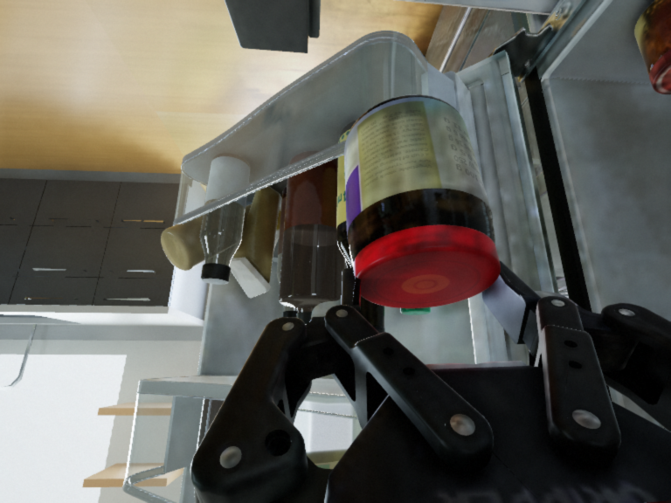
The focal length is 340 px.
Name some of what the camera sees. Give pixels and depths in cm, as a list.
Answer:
- jar (434, 180): 13.8 cm

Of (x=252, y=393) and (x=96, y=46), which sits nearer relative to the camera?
(x=252, y=393)

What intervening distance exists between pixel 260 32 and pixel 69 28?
1390 mm

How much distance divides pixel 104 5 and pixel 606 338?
162.9 cm

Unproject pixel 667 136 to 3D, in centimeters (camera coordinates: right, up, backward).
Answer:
(33.8, 11.7, -34.6)

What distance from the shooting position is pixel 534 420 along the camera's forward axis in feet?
0.256

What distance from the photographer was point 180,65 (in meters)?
1.394

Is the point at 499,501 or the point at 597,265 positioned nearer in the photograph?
the point at 499,501

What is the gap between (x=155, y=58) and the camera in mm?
1363

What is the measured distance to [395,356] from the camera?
0.092 meters

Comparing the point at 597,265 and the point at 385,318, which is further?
the point at 385,318

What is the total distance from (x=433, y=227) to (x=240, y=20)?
0.342 m

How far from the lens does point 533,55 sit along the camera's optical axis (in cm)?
36.9

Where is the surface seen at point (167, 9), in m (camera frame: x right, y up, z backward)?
(-0.583, 0.841, -1.175)

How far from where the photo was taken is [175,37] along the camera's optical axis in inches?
50.34

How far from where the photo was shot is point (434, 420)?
0.072m

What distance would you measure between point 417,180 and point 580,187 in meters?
0.270

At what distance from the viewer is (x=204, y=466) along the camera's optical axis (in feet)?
0.230
